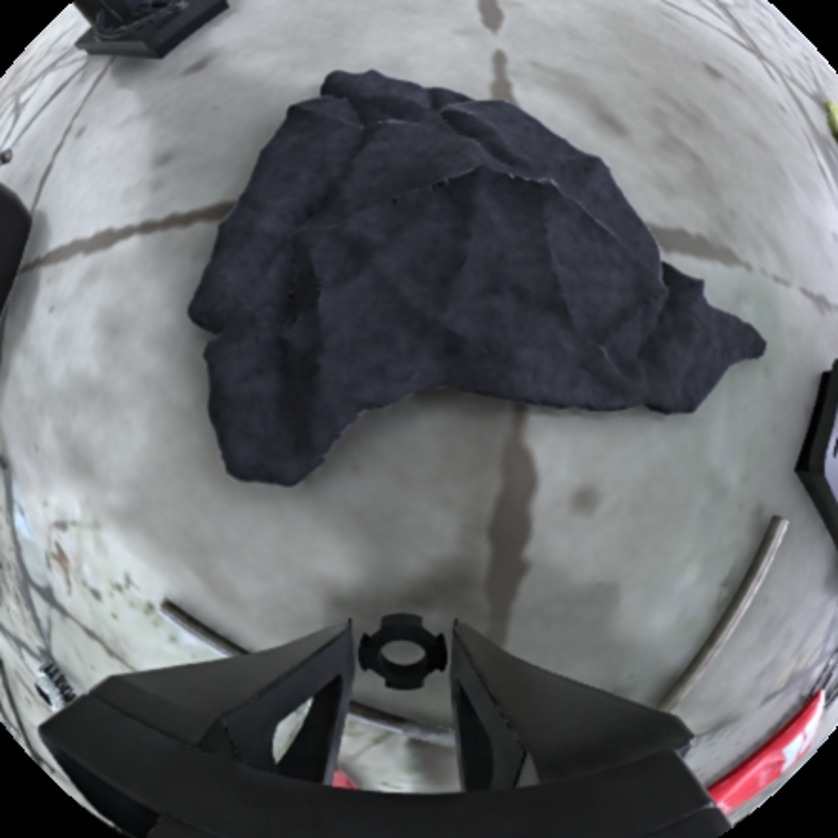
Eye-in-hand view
Going by the picture from the wrist, should the gripper shift up or shift down to point at the metal bar located at (780, 528)?
A. up
B. down
Answer:
A
What's the approach-axis offset to the metal bar located at (780, 528) from the fingertips?
Answer:
1.2 cm
Left or right of the claw is the metal bar located at (780, 528)?
A. left
B. right
Answer:
B
